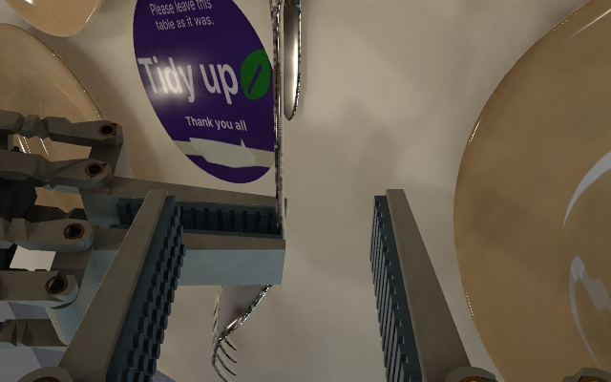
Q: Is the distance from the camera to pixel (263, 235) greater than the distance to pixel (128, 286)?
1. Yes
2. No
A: 1
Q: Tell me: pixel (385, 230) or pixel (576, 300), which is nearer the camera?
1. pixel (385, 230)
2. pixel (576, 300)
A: 1
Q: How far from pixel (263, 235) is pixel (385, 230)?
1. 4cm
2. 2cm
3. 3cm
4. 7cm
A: 4
